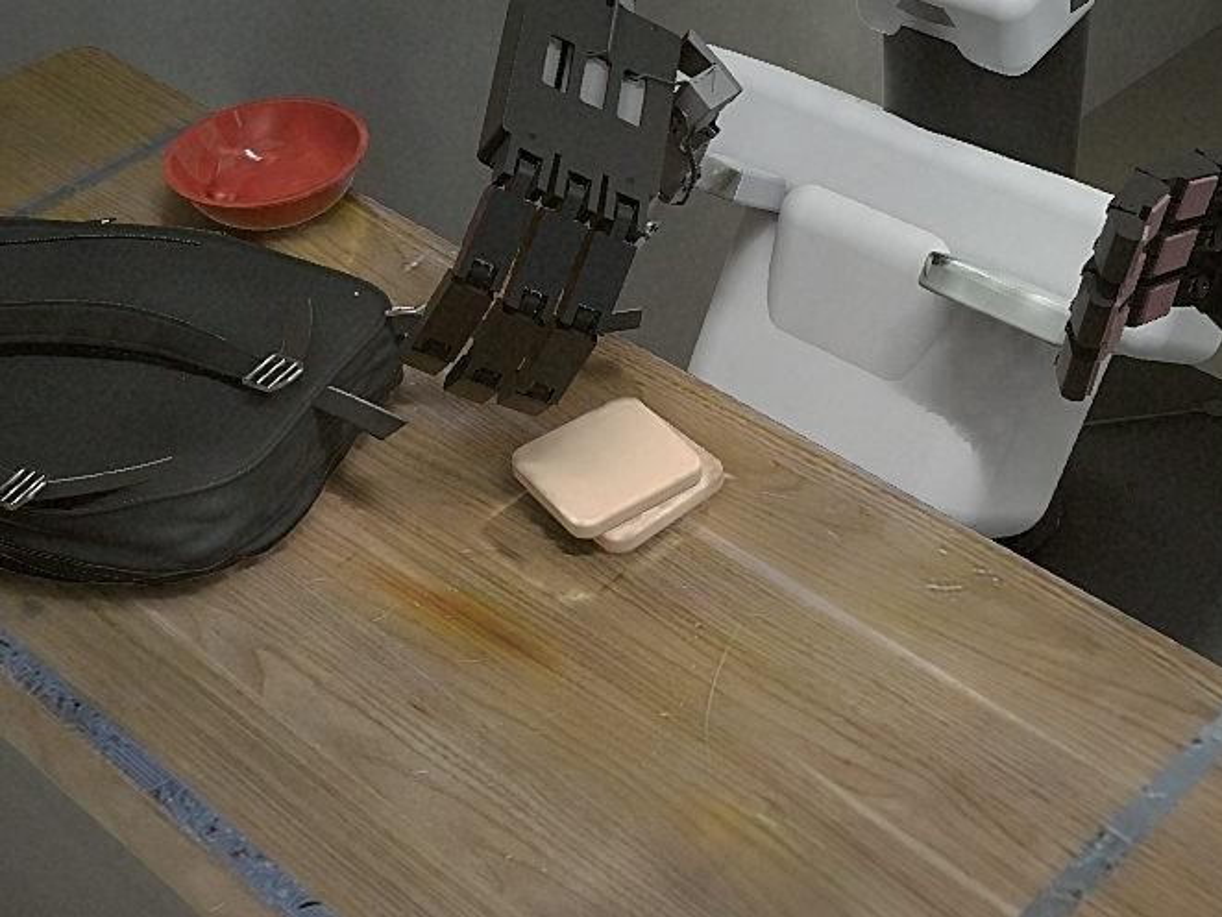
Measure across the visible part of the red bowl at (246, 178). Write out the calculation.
Real size ≈ 16.2 cm
Edge pixels: (162, 163), (358, 163)
Size in the image = 358 − 162 = 196 px
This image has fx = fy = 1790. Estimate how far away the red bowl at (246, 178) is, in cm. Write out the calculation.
Distance = focal length × real size / size in the image = 1790 × 16.2 / 196 = 147.9 cm
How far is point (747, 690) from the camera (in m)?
1.053
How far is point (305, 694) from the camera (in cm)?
107.1
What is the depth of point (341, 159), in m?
1.489
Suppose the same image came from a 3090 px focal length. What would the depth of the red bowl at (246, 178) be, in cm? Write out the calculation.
Distance = focal length × real size / size in the image = 3090 × 16.2 / 196 = 255.4 cm
